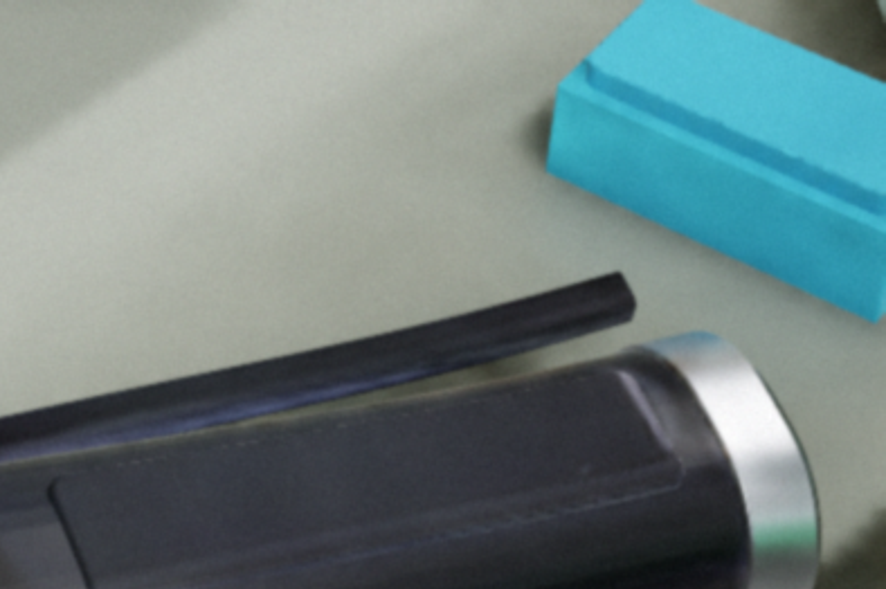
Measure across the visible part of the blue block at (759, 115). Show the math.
Actual size ≈ 3.7 cm
Edges: (701, 242), (792, 45)
Size in the image = √((792 - 701)² + (242 - 45)²) = 217 px
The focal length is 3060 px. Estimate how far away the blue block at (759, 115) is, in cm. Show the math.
Distance from the camera = focal length × actual size / size in the image = 3060 × 3.7 / 217 = 52.2 cm
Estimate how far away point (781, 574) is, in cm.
42.5
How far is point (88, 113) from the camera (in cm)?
53.4
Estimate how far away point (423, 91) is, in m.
0.543
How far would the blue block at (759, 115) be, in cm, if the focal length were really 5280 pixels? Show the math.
Distance from the camera = focal length × actual size / size in the image = 5280 × 3.7 / 217 = 90.0 cm
